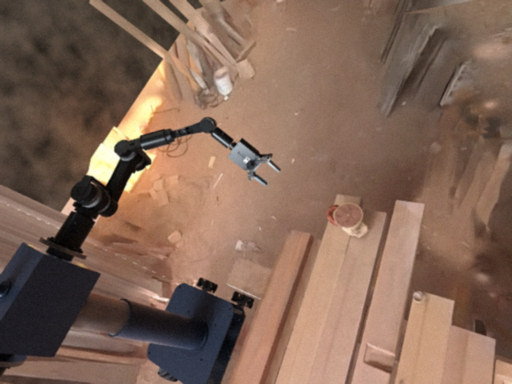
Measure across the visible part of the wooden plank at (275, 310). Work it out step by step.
True size ≈ 11.1 cm
Endpoints: (258, 304), (287, 315)
Size in pixels = √((287 - 258)² + (315 - 304)²) = 31 px
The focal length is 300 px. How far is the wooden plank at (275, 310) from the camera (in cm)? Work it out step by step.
Distance = focal length × true size / size in pixels = 300 × 11.1 / 31 = 107.4 cm
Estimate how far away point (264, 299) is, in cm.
109.6
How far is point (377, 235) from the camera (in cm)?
109.7
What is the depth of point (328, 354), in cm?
96.2
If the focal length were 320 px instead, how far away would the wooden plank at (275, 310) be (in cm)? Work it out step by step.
Distance = focal length × true size / size in pixels = 320 × 11.1 / 31 = 114.6 cm
